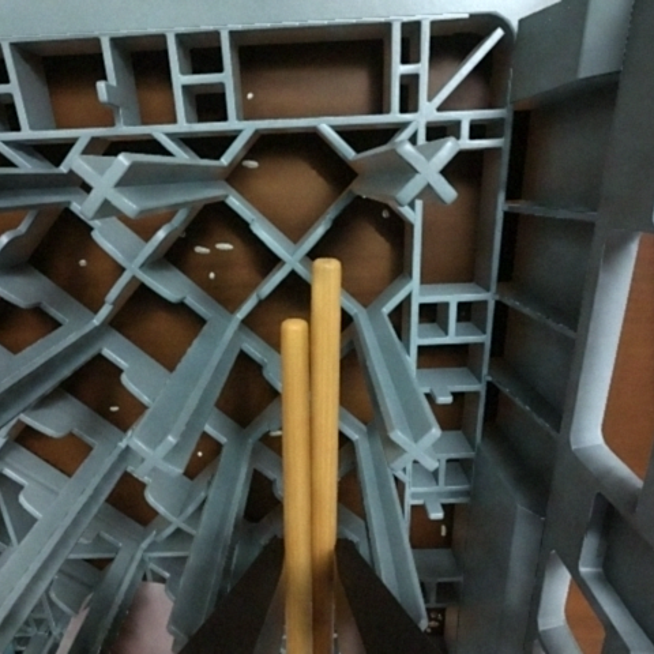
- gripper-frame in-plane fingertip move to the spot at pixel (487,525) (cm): 6.8 to the right / 3.4 down
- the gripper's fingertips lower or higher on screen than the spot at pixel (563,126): lower
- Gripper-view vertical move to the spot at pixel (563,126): up
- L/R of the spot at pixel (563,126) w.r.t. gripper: right
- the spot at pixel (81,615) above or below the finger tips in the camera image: below
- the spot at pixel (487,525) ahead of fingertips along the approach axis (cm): 4.5
